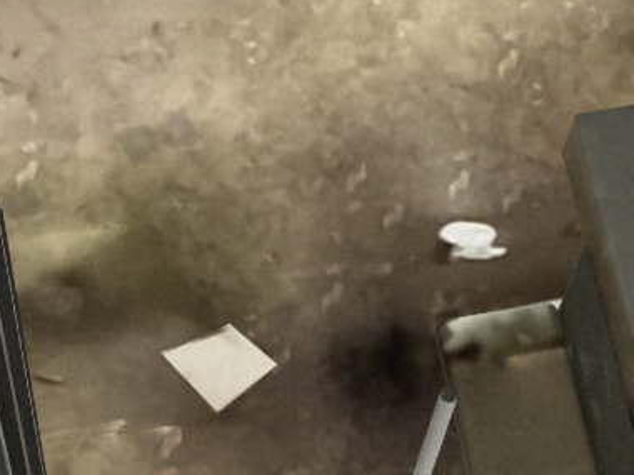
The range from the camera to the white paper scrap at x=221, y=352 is 5.0 m.
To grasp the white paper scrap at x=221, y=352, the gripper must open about 0.1 m.
